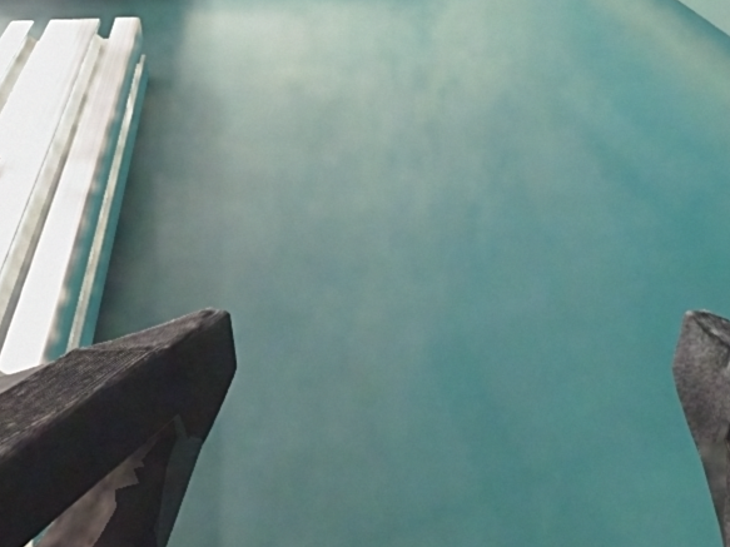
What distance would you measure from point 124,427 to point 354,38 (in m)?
0.469

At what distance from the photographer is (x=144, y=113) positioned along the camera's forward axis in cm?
46.9

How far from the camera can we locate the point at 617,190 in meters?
0.385

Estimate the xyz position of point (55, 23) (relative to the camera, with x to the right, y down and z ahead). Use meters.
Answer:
(-0.147, -0.120, 0.490)

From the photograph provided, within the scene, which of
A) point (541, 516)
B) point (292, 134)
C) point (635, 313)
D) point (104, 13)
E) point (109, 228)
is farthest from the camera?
point (104, 13)

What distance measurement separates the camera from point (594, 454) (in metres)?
0.249

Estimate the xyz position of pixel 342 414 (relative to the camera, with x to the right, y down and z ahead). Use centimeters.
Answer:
(-0.6, 3.9, 26.8)

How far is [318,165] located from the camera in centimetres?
41.3

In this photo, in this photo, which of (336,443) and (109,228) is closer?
(336,443)

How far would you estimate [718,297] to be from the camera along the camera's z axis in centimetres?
31.3

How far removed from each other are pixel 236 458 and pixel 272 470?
0.011 meters

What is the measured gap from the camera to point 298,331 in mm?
305

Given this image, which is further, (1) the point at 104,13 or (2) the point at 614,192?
(1) the point at 104,13

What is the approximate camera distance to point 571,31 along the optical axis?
0.570 metres

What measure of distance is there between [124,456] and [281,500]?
0.122 m

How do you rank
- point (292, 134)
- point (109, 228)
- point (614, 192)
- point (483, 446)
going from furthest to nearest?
point (292, 134), point (614, 192), point (109, 228), point (483, 446)

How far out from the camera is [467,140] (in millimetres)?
433

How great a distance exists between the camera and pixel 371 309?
31.4 centimetres

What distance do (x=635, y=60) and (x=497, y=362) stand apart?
0.974ft

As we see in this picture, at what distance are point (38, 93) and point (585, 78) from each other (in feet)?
0.863

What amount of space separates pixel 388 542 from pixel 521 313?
0.107 metres

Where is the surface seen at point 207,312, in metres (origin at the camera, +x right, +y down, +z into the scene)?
(-0.025, 0.006, 0.159)

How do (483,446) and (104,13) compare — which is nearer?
(483,446)
